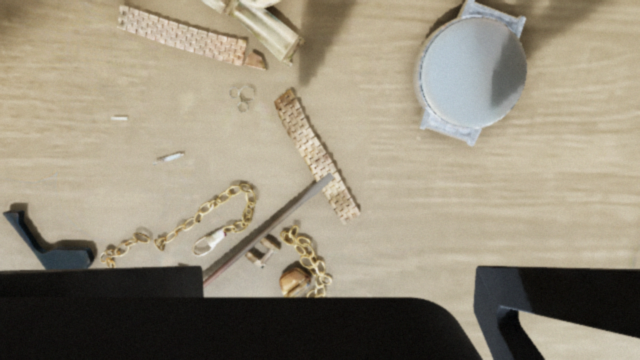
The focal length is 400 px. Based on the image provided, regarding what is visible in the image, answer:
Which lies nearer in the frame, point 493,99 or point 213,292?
point 493,99

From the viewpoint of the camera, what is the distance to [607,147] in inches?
7.36

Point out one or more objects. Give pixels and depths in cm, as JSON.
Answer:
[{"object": "short gold chain", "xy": [290, 235], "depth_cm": 18.8}, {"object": "silver round watch case", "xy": [488, 71], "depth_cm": 16.7}, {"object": "long gold chain", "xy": [211, 238], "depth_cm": 18.8}]

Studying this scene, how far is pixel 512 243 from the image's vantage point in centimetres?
19.5

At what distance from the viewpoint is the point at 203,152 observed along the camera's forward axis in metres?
0.183

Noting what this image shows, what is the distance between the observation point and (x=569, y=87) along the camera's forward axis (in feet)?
0.594

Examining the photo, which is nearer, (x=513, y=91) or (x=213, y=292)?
(x=513, y=91)

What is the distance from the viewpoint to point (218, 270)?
7.34 inches

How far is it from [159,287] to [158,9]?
0.133 m

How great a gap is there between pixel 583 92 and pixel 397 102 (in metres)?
0.085

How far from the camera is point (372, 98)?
180 millimetres

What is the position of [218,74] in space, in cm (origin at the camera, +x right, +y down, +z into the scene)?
(-4.5, -4.7, 17.6)

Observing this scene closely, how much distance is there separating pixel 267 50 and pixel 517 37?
0.107 metres

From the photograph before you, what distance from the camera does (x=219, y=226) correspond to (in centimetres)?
19.0

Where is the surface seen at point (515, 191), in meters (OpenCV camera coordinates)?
(0.094, 0.006, 0.190)

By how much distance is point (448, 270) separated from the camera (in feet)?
0.648

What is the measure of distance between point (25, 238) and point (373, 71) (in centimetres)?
17.8
